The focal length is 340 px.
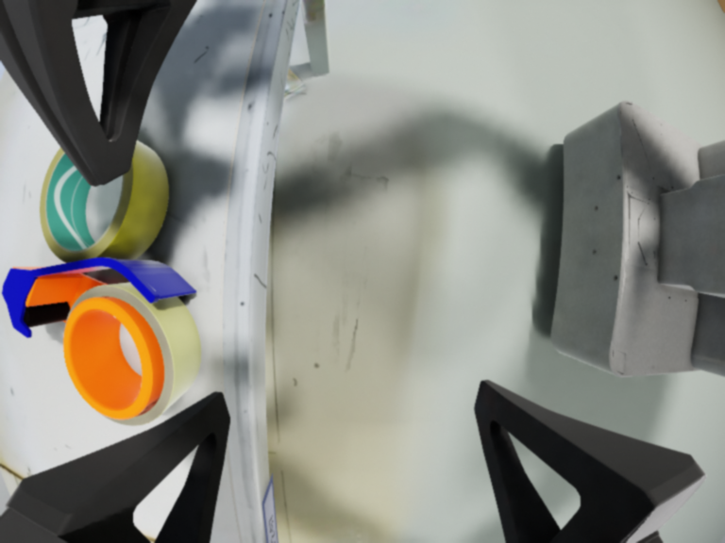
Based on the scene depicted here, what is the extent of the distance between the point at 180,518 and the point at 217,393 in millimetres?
45

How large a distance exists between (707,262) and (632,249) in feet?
0.453

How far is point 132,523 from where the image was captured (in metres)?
0.045

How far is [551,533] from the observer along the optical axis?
0.220 feet

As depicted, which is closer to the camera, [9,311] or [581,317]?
[9,311]

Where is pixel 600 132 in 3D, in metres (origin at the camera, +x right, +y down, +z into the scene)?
(0.443, -0.259, 0.482)

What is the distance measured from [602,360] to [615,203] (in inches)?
10.48

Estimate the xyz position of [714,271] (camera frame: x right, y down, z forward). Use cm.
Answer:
(52.8, 0.1, 31.0)

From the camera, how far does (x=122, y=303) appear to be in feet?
0.525

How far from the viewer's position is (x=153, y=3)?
6.7 centimetres

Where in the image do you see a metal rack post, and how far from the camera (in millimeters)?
(320, 45), 551 millimeters

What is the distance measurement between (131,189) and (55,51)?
13.0 centimetres

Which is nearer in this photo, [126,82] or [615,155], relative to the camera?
[126,82]

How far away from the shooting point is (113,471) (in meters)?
0.047

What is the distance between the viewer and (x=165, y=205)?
203 mm

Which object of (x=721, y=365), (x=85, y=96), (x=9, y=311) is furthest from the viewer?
(x=721, y=365)

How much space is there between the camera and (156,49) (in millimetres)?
79

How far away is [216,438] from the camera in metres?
0.094
